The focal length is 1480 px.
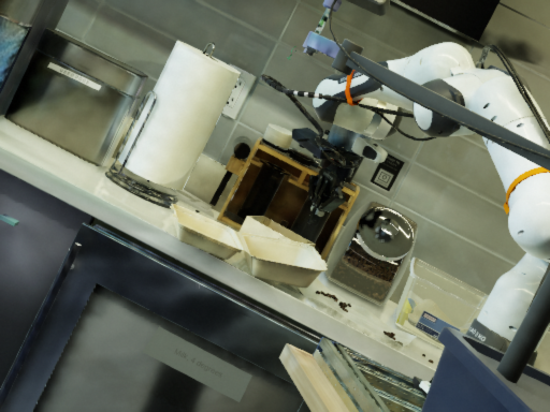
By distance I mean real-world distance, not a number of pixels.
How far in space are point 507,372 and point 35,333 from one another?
43.86 inches

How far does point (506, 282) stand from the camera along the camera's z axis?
242.2 centimetres

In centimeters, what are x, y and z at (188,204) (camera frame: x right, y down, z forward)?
(-19.2, -0.4, 327.7)

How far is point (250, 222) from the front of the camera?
3.082 meters

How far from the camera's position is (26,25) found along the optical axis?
3000mm

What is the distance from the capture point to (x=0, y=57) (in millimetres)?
3061

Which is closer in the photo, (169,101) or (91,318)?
(91,318)

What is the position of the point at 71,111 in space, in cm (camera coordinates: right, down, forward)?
(-43.3, -20.2, 314.6)

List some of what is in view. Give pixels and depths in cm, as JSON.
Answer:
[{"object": "metal paper towel holder", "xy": [149, 185], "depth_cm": 308.3}, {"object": "takeout clamshell container", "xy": [290, 261], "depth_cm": 300.5}, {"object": "steel bin", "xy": [69, 94], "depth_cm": 314.4}, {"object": "white paper towel roll", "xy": [183, 133], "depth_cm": 303.3}]

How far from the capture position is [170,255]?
110.97 inches

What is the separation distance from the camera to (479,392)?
1887mm

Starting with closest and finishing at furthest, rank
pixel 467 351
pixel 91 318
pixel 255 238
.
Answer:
pixel 467 351
pixel 91 318
pixel 255 238

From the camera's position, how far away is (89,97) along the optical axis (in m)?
3.139

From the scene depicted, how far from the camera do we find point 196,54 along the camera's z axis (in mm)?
3016

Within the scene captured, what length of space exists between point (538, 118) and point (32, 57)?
120.3 cm

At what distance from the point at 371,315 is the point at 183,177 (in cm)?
48.4

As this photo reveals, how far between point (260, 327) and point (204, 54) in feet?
2.109

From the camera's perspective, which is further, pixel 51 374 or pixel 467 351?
pixel 51 374
